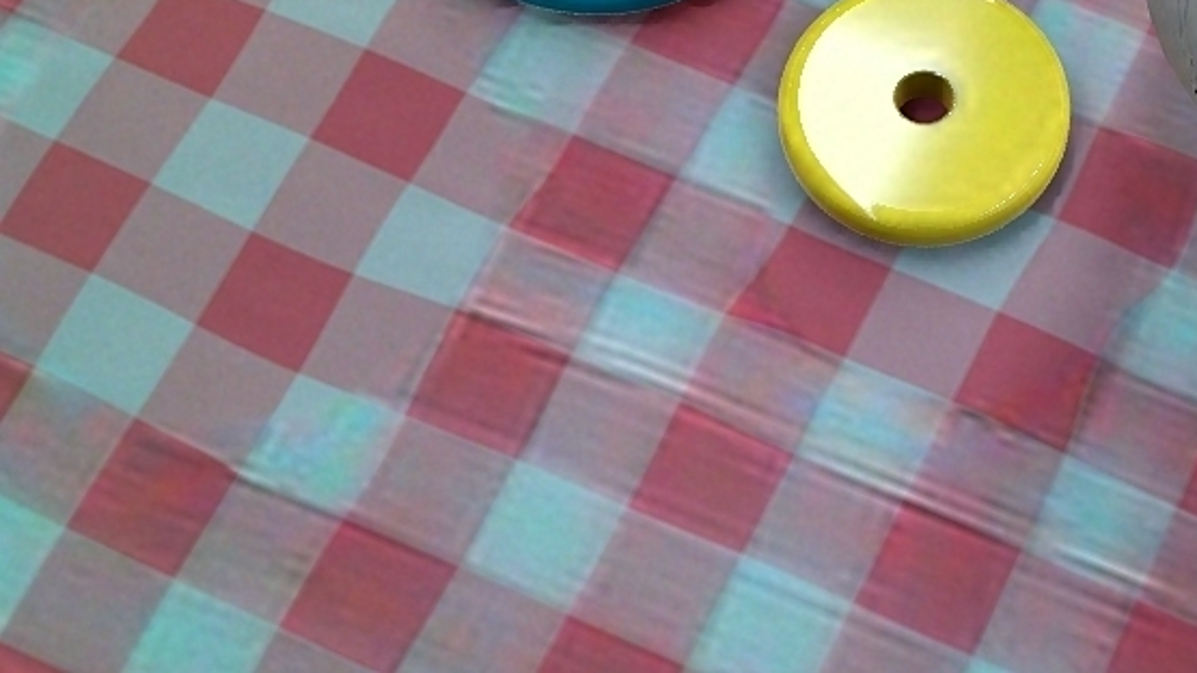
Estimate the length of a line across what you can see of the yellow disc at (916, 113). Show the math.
True span ≈ 7.5 cm
Edge pixels: (779, 113), (1069, 113)
Apparent span = 1069 - 779 = 290 px
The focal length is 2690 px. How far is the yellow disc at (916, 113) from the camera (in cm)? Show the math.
Depth = focal length · true span / apparent span = 2690 · 7.5 / 290 = 69.6 cm
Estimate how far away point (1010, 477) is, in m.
0.666
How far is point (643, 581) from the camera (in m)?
0.659
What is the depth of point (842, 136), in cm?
69.3
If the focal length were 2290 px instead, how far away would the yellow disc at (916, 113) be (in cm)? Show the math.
Depth = focal length · true span / apparent span = 2290 · 7.5 / 290 = 59.2 cm
